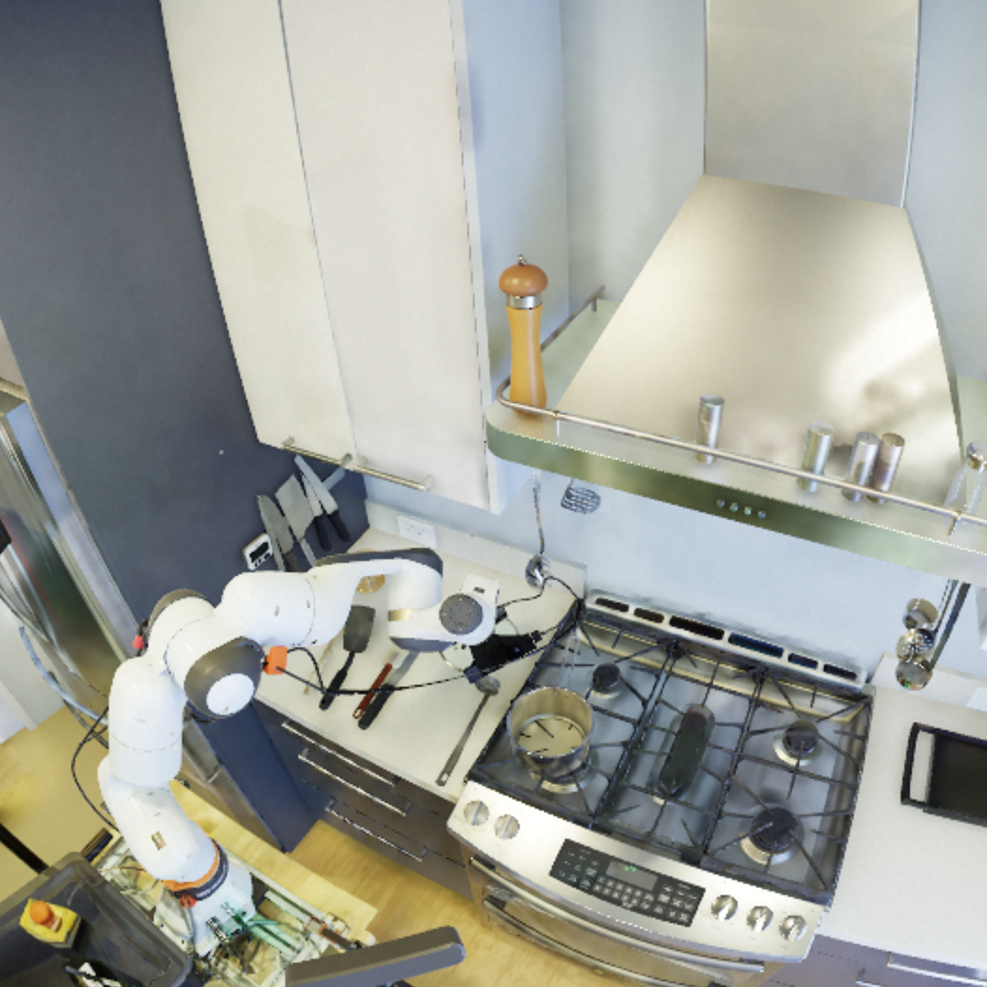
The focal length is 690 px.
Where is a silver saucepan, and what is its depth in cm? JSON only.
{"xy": [580, 713], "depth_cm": 135.4}
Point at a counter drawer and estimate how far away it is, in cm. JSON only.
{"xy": [344, 781], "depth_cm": 158.3}
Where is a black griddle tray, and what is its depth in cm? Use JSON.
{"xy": [986, 777], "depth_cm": 111.5}
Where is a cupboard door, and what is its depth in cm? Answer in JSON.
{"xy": [235, 44], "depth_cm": 96.4}
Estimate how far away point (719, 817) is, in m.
1.18
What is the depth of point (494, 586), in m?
1.25
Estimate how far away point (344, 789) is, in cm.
172.2
